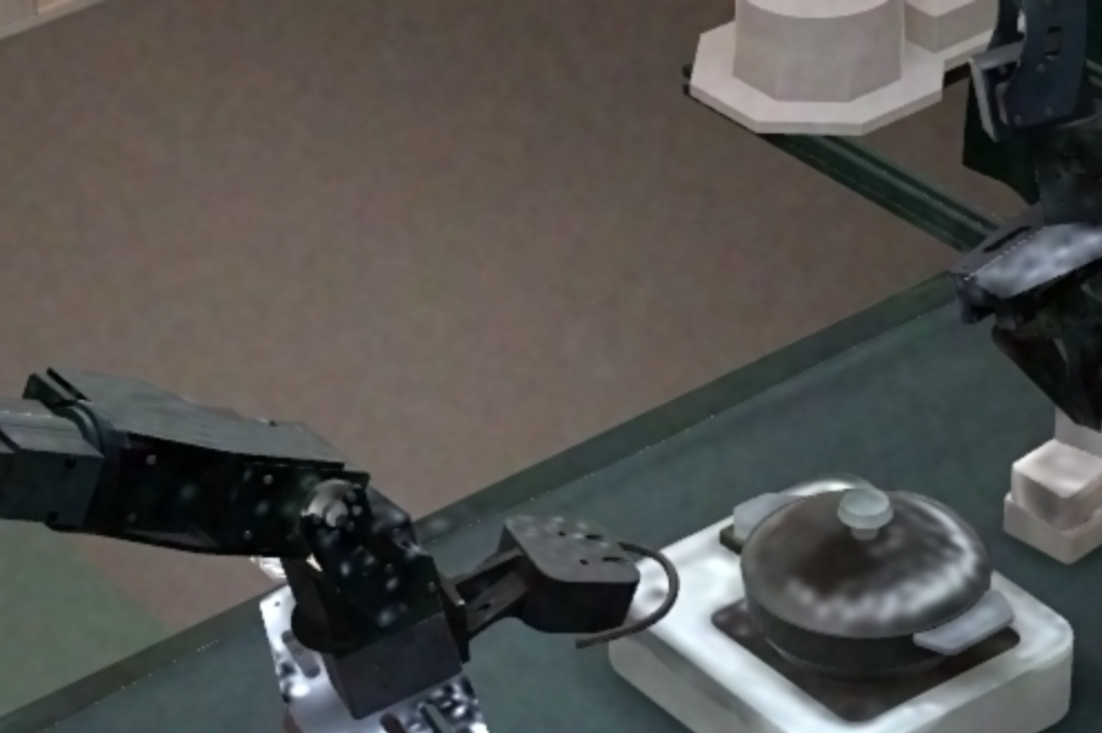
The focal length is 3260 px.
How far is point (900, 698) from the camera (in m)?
1.506
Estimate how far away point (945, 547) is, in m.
1.512
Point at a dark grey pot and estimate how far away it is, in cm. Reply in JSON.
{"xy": [903, 651], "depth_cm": 149.0}
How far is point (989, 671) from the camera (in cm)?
151.4
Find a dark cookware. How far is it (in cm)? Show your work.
Pixel: (823, 571)
Endpoints: (744, 561), (988, 561)
Size in pixels = 988 - 744 = 244 px
Physical size: about 11.3 cm
Distance = focal length * physical size / size in pixels = 3260 * 11.3 / 244 = 151.0 cm
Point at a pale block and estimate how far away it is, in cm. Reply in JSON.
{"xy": [1080, 491], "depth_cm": 162.5}
